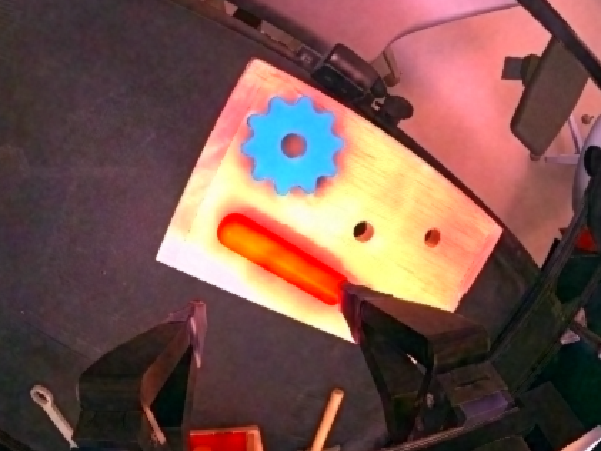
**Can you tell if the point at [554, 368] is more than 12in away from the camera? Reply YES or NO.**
YES

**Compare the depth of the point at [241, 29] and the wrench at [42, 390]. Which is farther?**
The wrench at [42, 390] lies farther out.

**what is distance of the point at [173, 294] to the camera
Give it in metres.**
Looks like 0.311m.

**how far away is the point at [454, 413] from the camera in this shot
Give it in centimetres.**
Estimated at 6.3cm.

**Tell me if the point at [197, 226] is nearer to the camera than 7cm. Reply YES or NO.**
NO

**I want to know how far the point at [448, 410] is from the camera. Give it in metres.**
The camera is 0.066m from the point at [448, 410].

